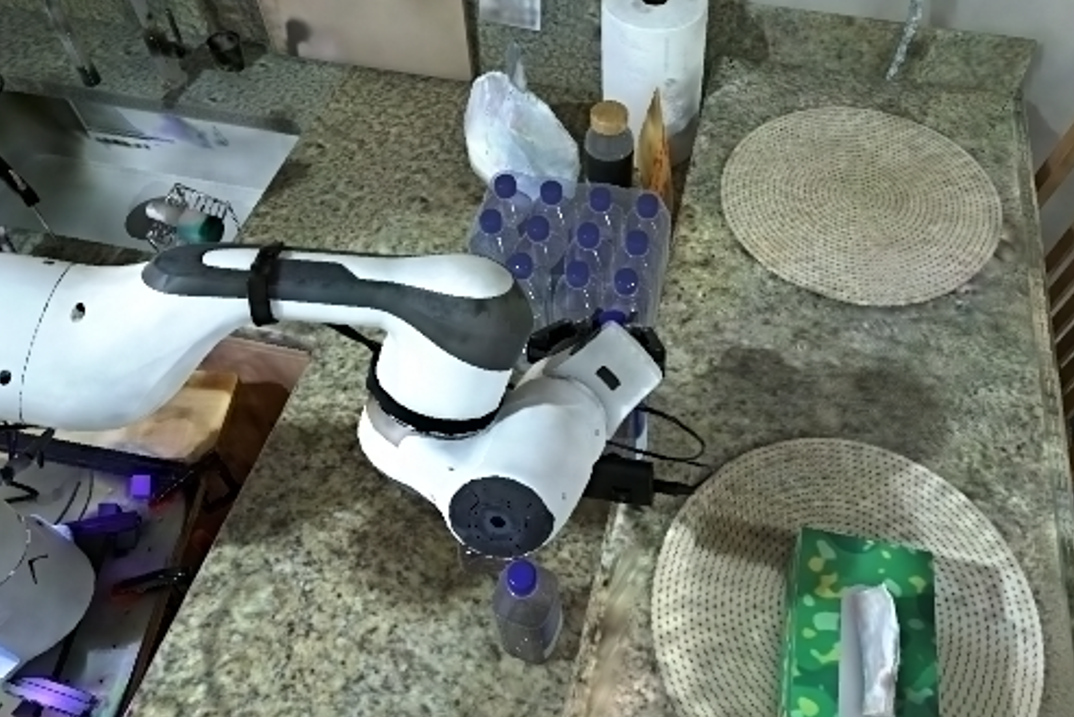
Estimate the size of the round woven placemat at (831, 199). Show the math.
Physical size ≈ 39.1 cm
Edge pixels: (722, 172), (999, 241)
Size in the image = √((999 − 722)² + (241 − 172)²) = 285 px
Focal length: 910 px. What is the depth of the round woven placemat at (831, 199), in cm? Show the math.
Distance from the camera = focal length × physical size ÷ size in the image = 910 × 39.1 ÷ 285 = 124.8 cm
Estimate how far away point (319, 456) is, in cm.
116.4
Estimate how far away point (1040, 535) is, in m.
0.972
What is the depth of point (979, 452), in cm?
103.6
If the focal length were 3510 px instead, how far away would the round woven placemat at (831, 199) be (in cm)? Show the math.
Distance from the camera = focal length × physical size ÷ size in the image = 3510 × 39.1 ÷ 285 = 481.5 cm
